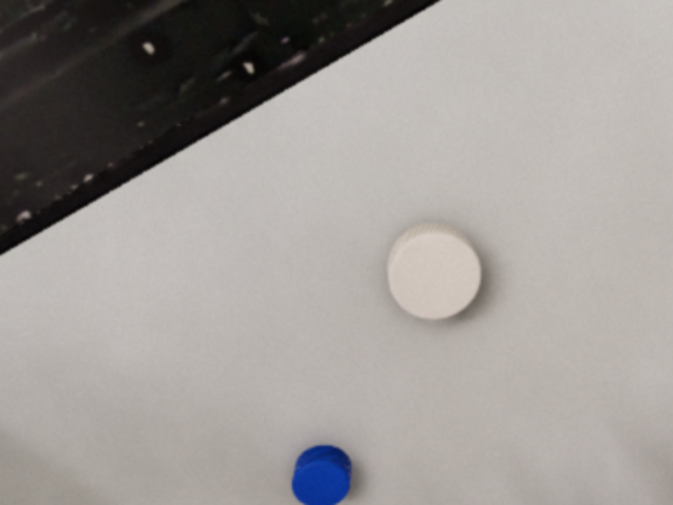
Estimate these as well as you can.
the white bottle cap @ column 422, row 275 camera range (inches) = 7.7
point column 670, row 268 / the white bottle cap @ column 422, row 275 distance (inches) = 5.1
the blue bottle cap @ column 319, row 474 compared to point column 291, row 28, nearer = point column 291, row 28
